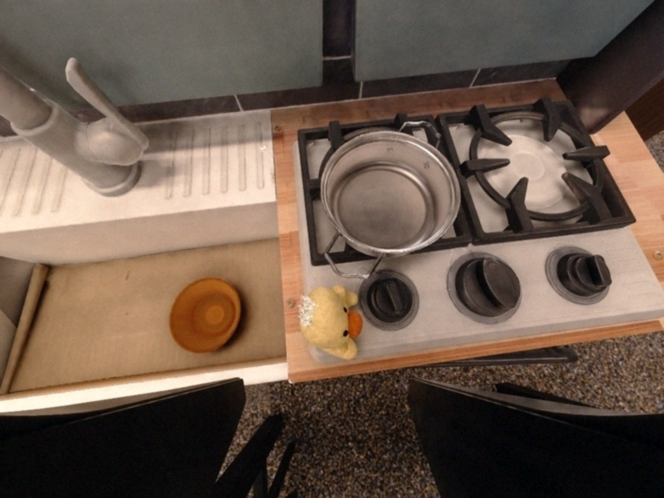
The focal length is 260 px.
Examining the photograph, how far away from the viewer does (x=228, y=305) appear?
1.009 feet

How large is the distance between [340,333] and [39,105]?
0.866 feet

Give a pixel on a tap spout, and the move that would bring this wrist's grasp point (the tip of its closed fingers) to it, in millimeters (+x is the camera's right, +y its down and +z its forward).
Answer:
[21,111], offset (-211, -147, 78)

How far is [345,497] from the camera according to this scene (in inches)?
23.66

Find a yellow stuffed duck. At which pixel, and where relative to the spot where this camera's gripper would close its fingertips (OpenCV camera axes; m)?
(329,332), offset (0.001, -0.007, 0.043)

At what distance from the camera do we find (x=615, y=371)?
0.68 m

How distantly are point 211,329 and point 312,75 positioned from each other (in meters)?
0.28

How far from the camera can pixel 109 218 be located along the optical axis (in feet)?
0.81

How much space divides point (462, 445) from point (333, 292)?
104 mm

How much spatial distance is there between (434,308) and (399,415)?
0.59 m

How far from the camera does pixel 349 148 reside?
0.20m

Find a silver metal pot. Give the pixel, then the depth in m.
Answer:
(386, 193), 0.213 m

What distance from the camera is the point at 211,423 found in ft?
0.24

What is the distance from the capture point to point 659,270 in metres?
0.23

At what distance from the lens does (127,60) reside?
19.0 cm

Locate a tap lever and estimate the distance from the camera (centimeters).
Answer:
[126,141], 21.2 centimeters

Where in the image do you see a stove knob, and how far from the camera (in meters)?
[574, 266], 0.200 meters

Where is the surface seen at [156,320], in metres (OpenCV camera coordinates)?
(-0.210, 0.086, 0.306)

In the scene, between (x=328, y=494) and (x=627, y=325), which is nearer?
(x=627, y=325)

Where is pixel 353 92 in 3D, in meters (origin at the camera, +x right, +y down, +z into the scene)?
(0.023, -0.169, 0.277)

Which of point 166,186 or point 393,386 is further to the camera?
point 393,386
